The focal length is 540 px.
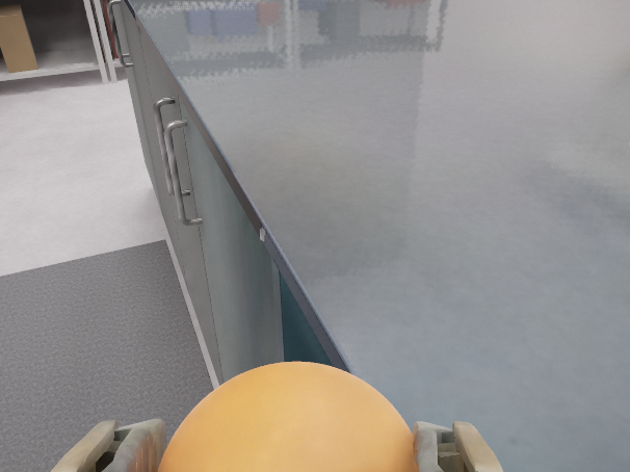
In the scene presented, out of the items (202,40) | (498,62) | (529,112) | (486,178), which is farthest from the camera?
(202,40)

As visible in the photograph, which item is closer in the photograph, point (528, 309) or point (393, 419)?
point (393, 419)

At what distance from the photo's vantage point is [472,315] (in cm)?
29.4

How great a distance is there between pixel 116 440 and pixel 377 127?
1.351ft

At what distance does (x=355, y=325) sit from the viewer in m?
0.288

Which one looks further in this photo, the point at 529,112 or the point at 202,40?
the point at 202,40

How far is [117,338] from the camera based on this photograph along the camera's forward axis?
147.0cm

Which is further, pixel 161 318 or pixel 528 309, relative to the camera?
pixel 161 318

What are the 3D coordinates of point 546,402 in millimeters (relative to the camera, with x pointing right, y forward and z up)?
(106, 246, -77)

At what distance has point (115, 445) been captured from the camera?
0.440 ft

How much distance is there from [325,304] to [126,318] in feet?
4.457

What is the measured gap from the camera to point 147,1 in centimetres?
95.9

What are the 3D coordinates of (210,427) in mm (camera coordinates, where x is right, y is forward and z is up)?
(-23, 120, -43)

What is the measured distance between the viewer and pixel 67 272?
170.6cm

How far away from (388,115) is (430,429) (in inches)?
16.89

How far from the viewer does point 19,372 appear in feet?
4.508

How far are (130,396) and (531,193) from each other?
1.172m

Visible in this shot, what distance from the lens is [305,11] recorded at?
0.887m

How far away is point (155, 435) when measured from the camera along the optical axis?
14.0 centimetres

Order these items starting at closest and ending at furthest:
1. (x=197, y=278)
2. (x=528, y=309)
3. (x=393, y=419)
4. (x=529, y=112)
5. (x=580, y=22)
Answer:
(x=393, y=419), (x=528, y=309), (x=529, y=112), (x=580, y=22), (x=197, y=278)

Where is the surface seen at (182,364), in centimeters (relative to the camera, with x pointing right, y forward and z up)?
(-34.2, 139.2, -33.1)

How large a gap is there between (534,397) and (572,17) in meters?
0.793

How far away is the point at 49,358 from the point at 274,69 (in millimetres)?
1131
